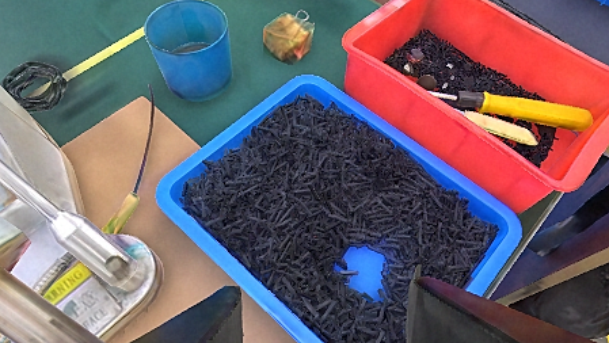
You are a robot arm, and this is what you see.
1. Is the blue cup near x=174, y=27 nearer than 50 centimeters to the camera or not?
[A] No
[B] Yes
[B] Yes
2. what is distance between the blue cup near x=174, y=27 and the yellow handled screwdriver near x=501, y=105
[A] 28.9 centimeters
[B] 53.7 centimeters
[A] 28.9 centimeters
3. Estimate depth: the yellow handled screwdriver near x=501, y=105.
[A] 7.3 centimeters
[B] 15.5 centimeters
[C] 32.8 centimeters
[C] 32.8 centimeters
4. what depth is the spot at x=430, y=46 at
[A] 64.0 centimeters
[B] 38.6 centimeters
[B] 38.6 centimeters
